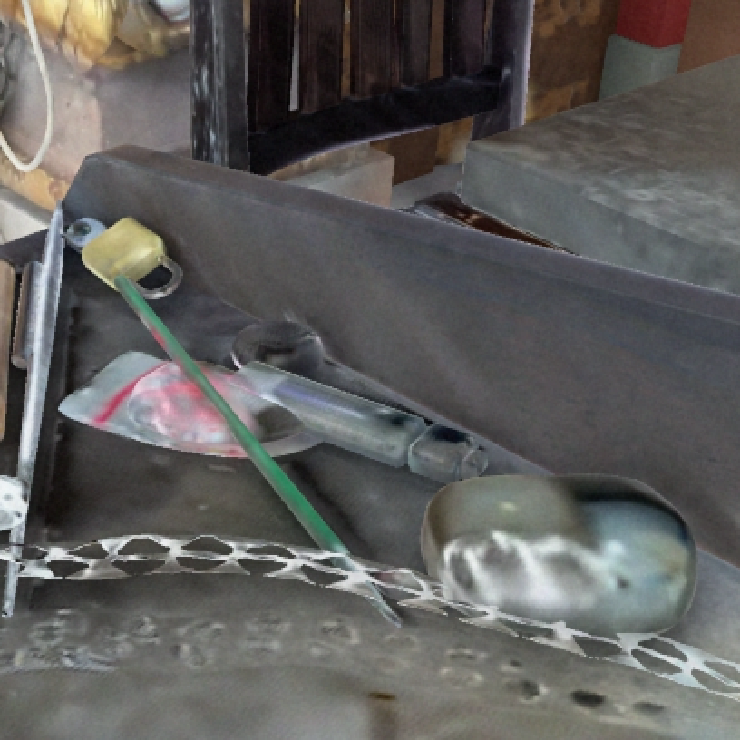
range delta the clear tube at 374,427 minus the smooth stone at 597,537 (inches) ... 2.4
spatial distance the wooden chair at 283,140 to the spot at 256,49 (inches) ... 4.0
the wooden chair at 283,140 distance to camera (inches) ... 55.1
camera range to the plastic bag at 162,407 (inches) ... 16.6
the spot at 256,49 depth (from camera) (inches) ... 52.4
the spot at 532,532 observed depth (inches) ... 14.0
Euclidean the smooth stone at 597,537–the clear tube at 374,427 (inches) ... 3.4
